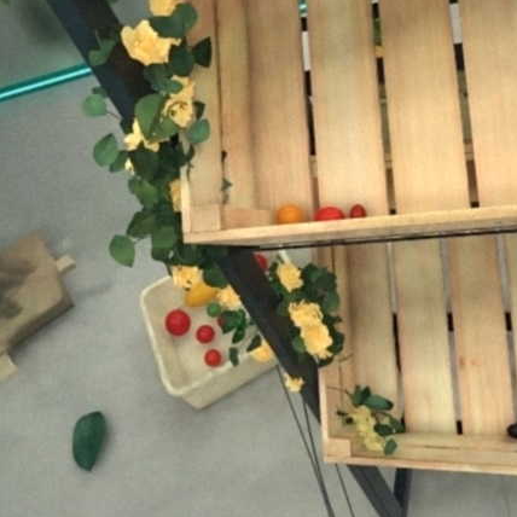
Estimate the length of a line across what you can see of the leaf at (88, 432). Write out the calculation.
Actual size ≈ 12.5 cm
Endpoints: (77, 465), (96, 411)
Size in the image = √((96 - 77)² + (465 - 411)²) = 57 px
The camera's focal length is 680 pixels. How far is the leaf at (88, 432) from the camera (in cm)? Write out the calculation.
Distance from the camera = focal length · actual size / size in the image = 680 · 12.5 / 57 = 149.1 cm
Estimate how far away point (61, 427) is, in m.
1.584
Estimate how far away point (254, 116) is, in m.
0.685
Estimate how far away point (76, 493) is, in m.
1.442
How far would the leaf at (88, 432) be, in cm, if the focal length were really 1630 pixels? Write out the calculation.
Distance from the camera = focal length · actual size / size in the image = 1630 · 12.5 / 57 = 357.5 cm
